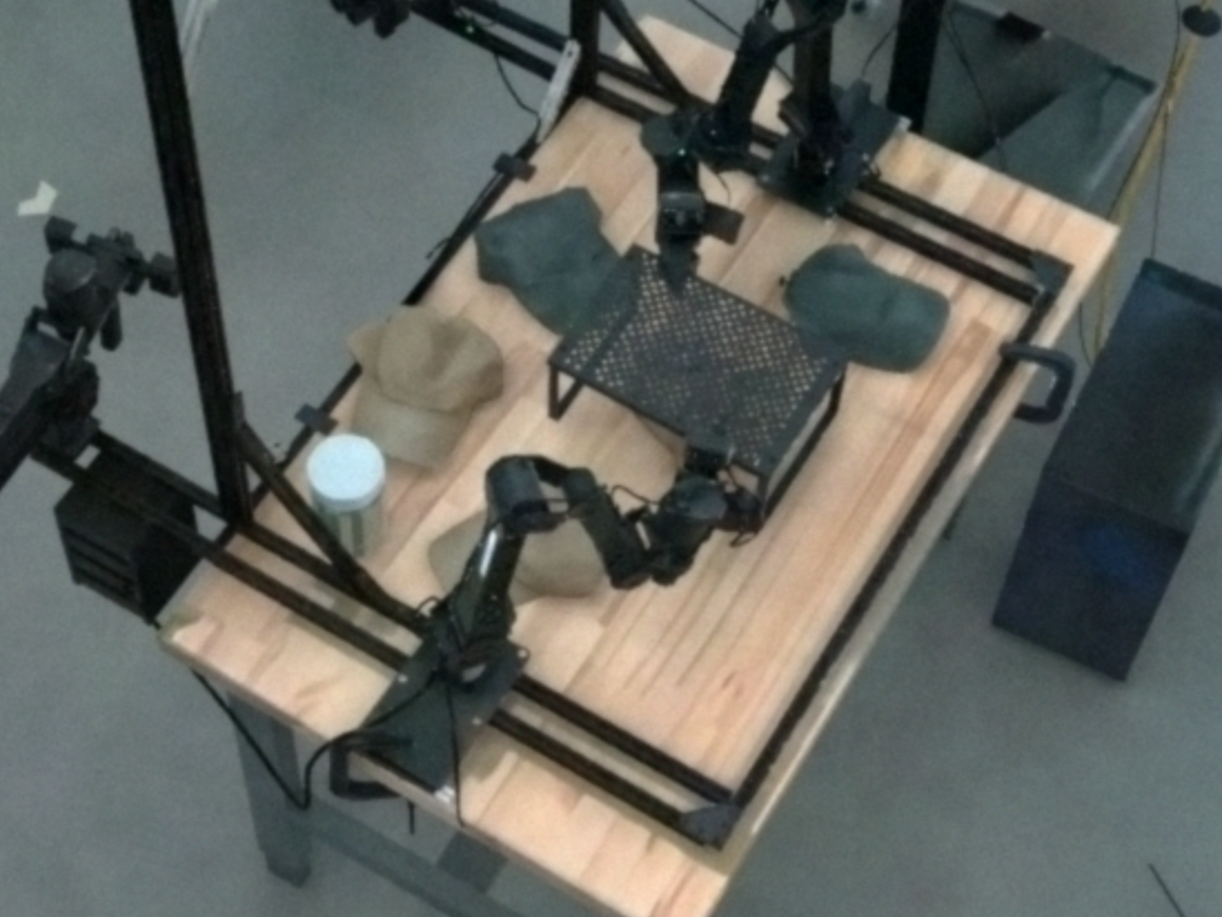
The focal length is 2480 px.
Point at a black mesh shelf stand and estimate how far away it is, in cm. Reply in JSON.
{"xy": [806, 401], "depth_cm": 309.7}
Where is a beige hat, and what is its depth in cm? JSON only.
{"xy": [444, 366], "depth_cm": 326.8}
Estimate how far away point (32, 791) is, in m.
3.852
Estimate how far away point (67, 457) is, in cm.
322.1
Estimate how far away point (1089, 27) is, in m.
4.780
